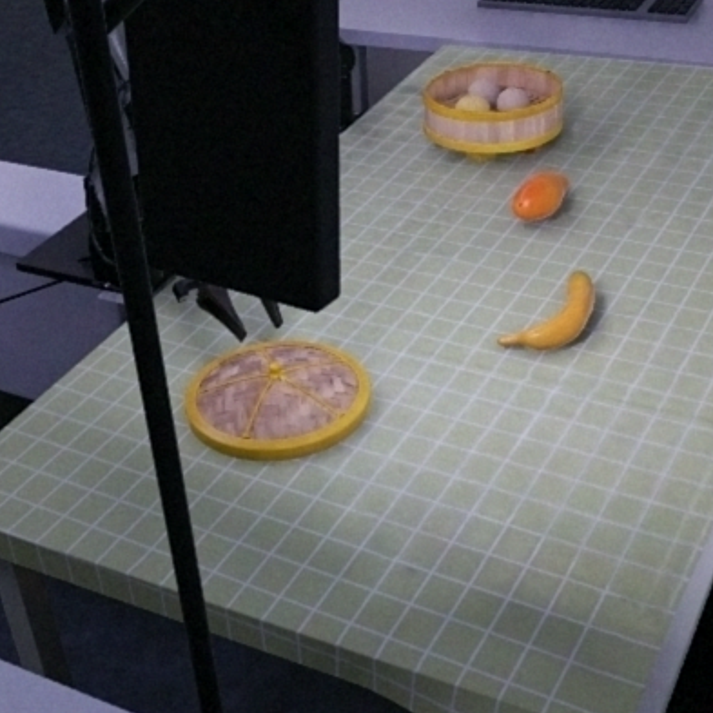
The estimated depth of pixel (476,184) from the camera is 6.1 feet.
The estimated depth of the yellow rimmed steamer basket seen at (548,118) from the camera is 6.2 feet.
The estimated depth of the yellow banana seen at (583,296) from the camera is 4.9 feet.
The estimated depth of the yellow rimmed steamer lid seen at (238,389) from the camera is 4.5 feet.
The estimated depth of the orange mango seen at (532,205) from the camera is 5.6 feet.
